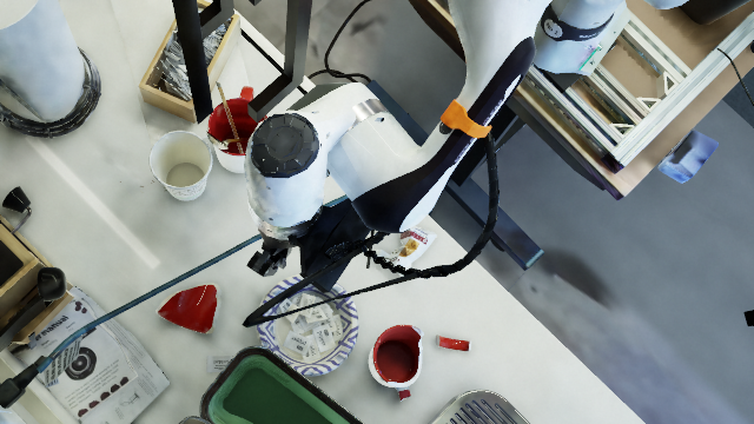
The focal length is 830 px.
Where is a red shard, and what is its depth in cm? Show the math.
Position in the image: (198, 315)
Endpoints: (167, 298), (219, 310)
Apparent size = √((219 − 167)² + (310 − 298)²) = 53 px
Actual size ≈ 7.7 cm
Distance = focal length × actual size / apparent size = 830 × 7.7 / 53 = 120.6 cm
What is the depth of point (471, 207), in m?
2.14
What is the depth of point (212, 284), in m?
1.25
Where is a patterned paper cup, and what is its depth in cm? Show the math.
Position in the image: (172, 164)
Endpoints: (159, 138), (205, 185)
Apparent size = √((205 − 159)² + (185 − 138)²) = 66 px
Actual size ≈ 9.9 cm
Distance = focal length × actual size / apparent size = 830 × 9.9 / 66 = 124.5 cm
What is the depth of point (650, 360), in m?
2.22
